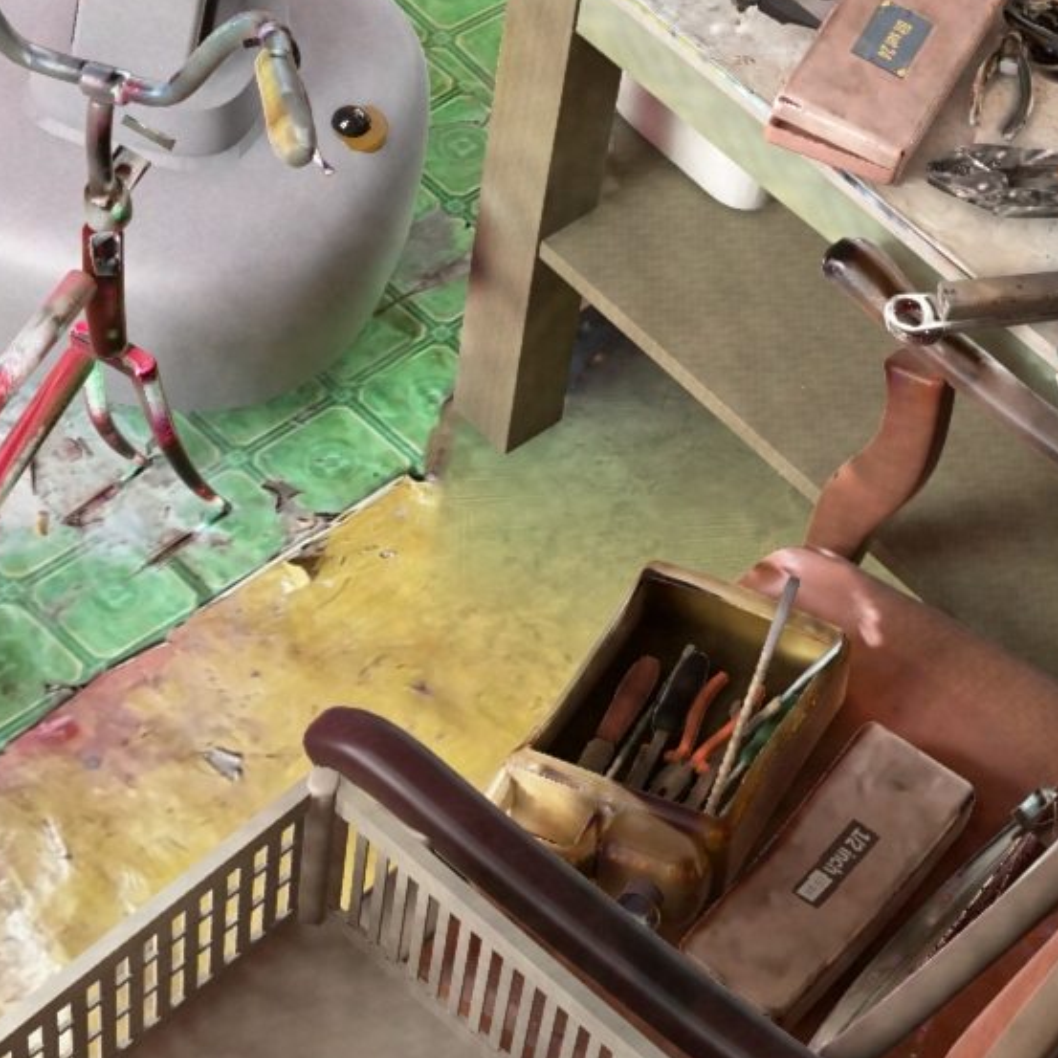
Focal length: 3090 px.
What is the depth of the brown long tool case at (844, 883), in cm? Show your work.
True size ≈ 11.0 cm
Opposite edges: (780, 830), (888, 921)
Apparent size = √((888 - 780)² + (921 - 830)²) = 141 px
Distance from the camera = focal length × true size / apparent size = 3090 × 11.0 / 141 = 241.1 cm
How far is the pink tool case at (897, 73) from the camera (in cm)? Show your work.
True size ≈ 12.0 cm
Opposite edges: (820, 27), (942, 101)
Apparent size = √((942 - 820)² + (101 - 27)²) = 143 px
Distance from the camera = focal length × true size / apparent size = 3090 × 12.0 / 143 = 259.3 cm
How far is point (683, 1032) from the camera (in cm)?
210.7
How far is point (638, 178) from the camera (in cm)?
306.8
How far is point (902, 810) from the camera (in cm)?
243.9
